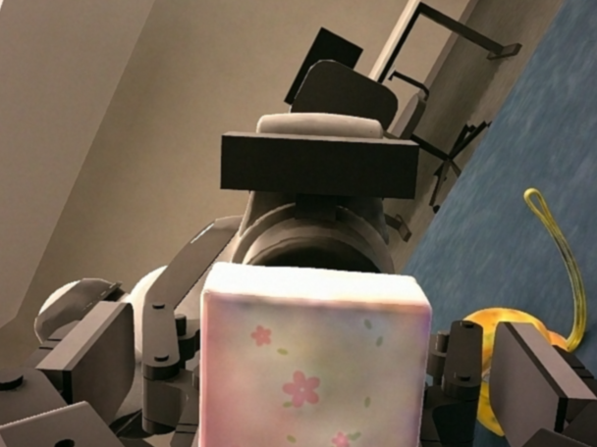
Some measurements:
Query: Looking at this photo, what's the depth of pixel (381,433) in mm?
Result: 141 millimetres
Query: What depth would a depth sensor at the camera report for pixel (448,322) in mm?
Result: 617 millimetres
Query: what is distance of pixel (433,258) to the camera
Give it in mm.
Result: 769 millimetres
Query: If I'm looking through this camera, how far away is pixel (222,365) in mm?
Result: 139 millimetres
Query: Let me know the depth of pixel (400,327). Give it in mm.
Result: 136 millimetres
Query: If I'm looking through this camera, how far away is pixel (540,163) in mm?
Result: 596 millimetres
